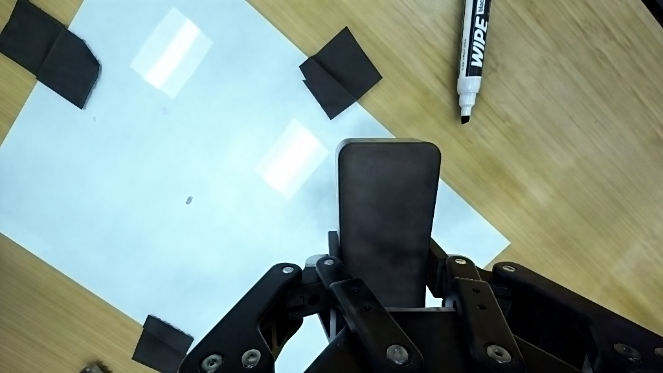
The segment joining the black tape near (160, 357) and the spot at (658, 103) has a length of 0.52 m.
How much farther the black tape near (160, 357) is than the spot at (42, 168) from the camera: 0.05 m.
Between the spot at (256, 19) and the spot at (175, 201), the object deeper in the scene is the spot at (175, 201).
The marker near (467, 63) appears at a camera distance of 0.20 m.
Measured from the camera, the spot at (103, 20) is 0.21 m away.
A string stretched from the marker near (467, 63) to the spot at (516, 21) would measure 0.06 m.
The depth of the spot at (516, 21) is 0.21 m.
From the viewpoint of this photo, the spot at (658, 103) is 0.22 m away.
